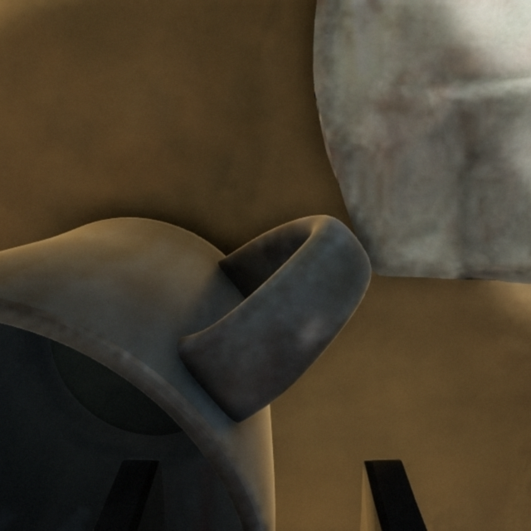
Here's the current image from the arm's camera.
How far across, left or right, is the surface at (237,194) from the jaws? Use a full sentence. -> To be in line with the surface at (237,194), the fingertips should slide 0.8 cm left.
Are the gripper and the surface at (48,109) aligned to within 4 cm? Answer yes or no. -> no
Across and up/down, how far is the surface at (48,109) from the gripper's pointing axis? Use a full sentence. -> Aligning the claw with the surface at (48,109) in gripper coordinates takes 5.9 cm left and 7.4 cm up.
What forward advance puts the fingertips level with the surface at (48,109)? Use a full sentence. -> In the gripper's forward direction, the gap from the tips to the surface at (48,109) measures 6.4 cm.
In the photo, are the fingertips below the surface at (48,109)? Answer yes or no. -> Yes.
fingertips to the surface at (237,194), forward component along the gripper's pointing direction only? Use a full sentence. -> Along the tool axis, the surface at (237,194) sits beyond the tool tip by 6.2 cm.
